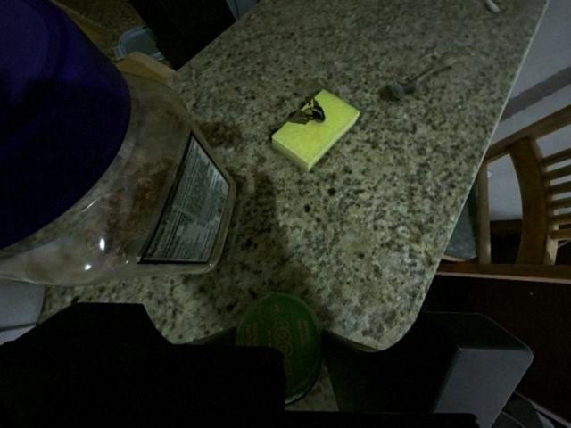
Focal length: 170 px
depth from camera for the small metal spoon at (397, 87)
Looks like 10.4 in.

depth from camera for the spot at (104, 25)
Looks like 20.2 in.

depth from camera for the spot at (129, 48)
Looks like 18.8 in.

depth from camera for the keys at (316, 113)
Looks like 9.3 in.

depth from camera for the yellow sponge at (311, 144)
Looks like 9.0 in.

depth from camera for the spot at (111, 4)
Looks like 21.3 in.

